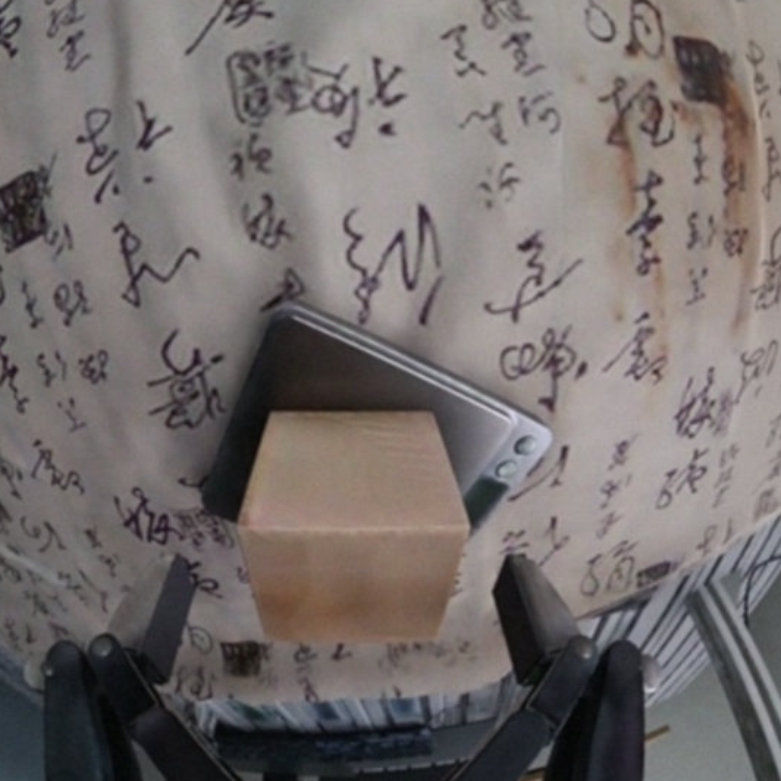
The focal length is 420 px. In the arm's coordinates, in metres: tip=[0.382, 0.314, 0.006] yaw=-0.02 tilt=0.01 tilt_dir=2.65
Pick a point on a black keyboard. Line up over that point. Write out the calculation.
Black keyboard: pixel (411, 747)
Spot straight below the gripper: (344, 471)
Error right in the image: about 0.076 m
Error up in the image: about -0.426 m
Image right, in the arm's axes = (cos(yaw), sin(yaw)) = (cos(-0.02), sin(-0.02)) = (1.000, -0.020)
Image up, in the arm's axes = (-sin(yaw), cos(yaw)) = (0.020, 1.000)
Move = error right * image right + error up * image up = 0.076 * (1.000, -0.020) + (-0.426) * (0.020, 1.000) = (0.067, -0.428) m
Target = tip + move = (0.382, 0.314) + (0.067, -0.428) = (0.449, -0.114) m
Distance to move = sqrt(0.067^2 + (-0.428)^2) = 0.433 m
Lined up to begin with (within 0.02 m)? 0.433 >= 0.02, so no
